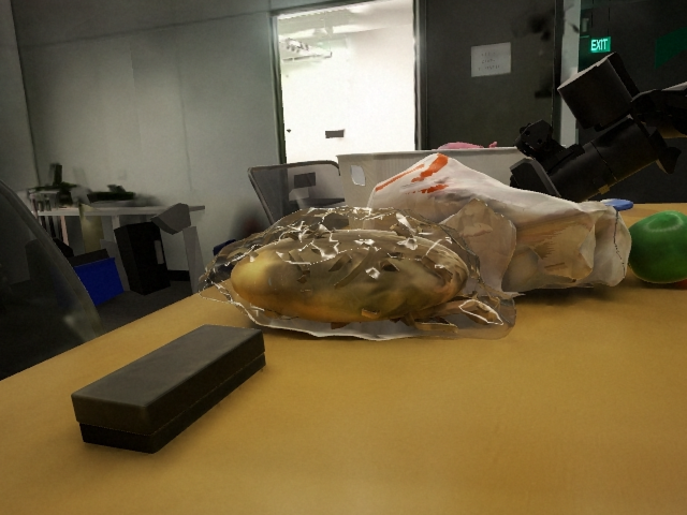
From the camera's viewpoint, is the dark long block at (119, 409) closer in than the crumpled clear bag at (351, 284)? Format: JSON
=> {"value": true}
What's the distance to the surface at (325, 497) from the camera position? (in centimetres) A rough figure will do. Format: JSON
=> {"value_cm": 23}
Depth-wise, which is further back, the surface at (409, 481) or the surface at (584, 399)? Format: JSON
=> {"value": "surface at (584, 399)"}
Kindly provide the distance between the crumpled clear bag at (351, 284) and the dark long block at (119, 409). (in centimetres) A rough figure will do. Format: JSON
=> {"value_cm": 19}
how far is the surface at (584, 399) from the surface at (480, 193) in real life
(in centimetres) A rough figure will do. Format: JSON
=> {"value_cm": 24}
The surface at (480, 193) nearer to the lens than the surface at (478, 363)? Format: JSON
=> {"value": false}
What's the distance to the surface at (551, 446) from the camera position? (in centimetres) A rough figure will do. Format: JSON
=> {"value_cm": 26}
Can you tell how far the surface at (158, 412) is from the camera? (in centimetres) A rough figure will do. Format: JSON
=> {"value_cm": 27}
